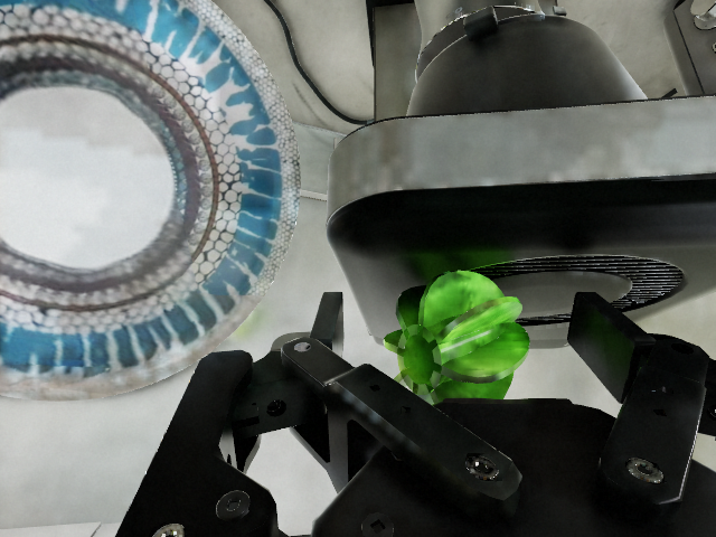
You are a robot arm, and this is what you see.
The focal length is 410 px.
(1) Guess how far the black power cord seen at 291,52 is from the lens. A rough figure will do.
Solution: 46 cm
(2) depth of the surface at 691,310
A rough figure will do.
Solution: 62 cm
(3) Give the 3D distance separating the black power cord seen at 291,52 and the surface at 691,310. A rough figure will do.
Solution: 68 cm
